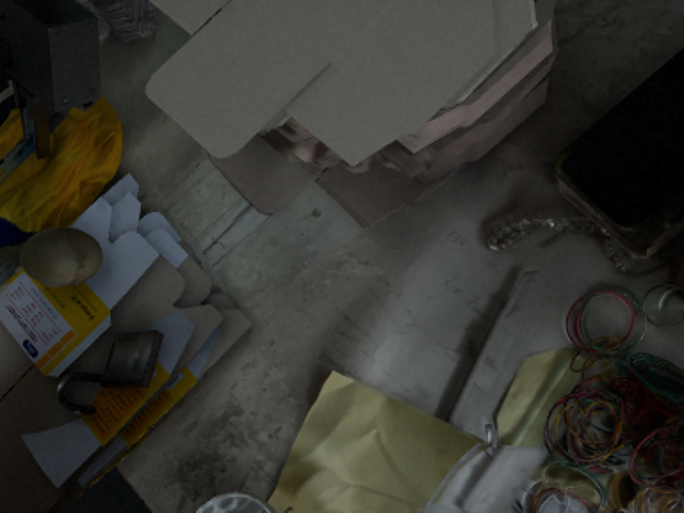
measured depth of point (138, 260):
0.684m
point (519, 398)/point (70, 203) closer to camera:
point (519, 398)
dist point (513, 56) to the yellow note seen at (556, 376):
0.227m
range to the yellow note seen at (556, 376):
0.572m
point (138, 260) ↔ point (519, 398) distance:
0.330m
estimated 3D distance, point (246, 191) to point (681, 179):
0.348m
